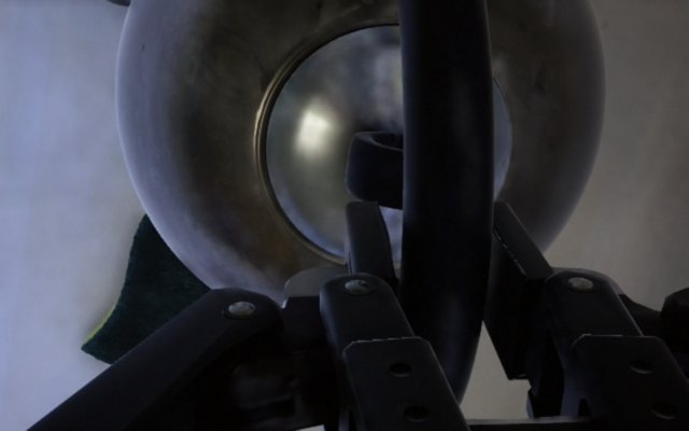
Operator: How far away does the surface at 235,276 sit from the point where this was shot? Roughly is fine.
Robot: 27 cm
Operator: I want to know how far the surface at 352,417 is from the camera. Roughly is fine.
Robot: 10 cm
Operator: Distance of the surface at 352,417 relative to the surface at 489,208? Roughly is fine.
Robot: 6 cm
